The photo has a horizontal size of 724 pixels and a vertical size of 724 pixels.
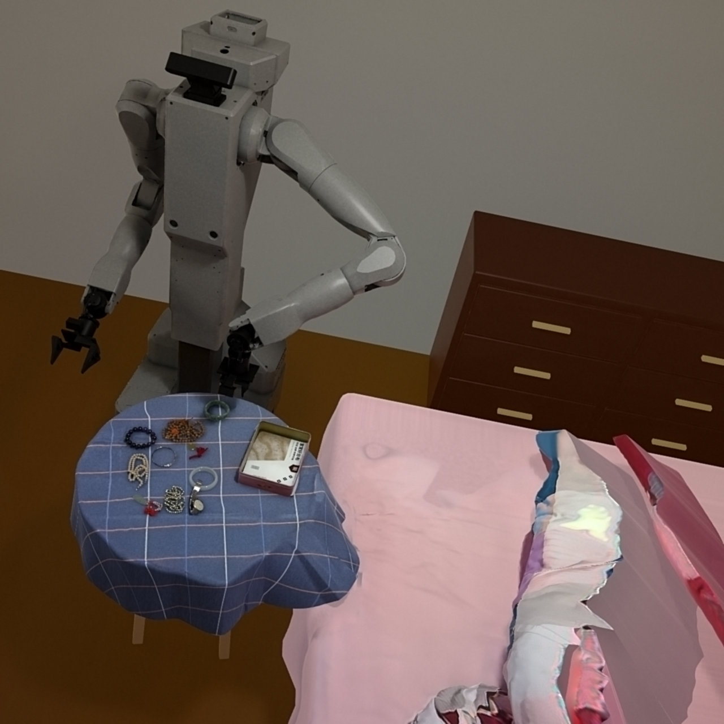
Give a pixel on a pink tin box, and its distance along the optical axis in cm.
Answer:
(305,438), 240.9 cm

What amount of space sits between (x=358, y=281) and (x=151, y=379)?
1160 millimetres

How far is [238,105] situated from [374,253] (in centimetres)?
52.1

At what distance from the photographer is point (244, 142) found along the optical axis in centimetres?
230.1

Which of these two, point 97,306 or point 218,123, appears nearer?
point 218,123

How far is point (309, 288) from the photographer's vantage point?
224.9 cm

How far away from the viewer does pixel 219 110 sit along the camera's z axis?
2.19 m

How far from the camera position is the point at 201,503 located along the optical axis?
2.20 metres

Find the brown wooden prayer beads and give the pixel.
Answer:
[183,421]

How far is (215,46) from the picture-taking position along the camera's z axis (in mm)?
2277

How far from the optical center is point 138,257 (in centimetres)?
265.4

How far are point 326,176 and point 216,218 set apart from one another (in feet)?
1.15

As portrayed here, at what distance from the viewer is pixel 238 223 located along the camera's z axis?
8.435 ft

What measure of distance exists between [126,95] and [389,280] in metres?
0.88

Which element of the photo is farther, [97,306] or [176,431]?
[97,306]

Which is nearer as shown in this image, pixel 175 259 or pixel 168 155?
pixel 168 155

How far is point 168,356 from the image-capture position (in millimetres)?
3121

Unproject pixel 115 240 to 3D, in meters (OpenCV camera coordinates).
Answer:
(-0.755, -0.374, 2.619)

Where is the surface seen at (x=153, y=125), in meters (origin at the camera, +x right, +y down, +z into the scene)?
(-0.580, -0.657, 2.371)
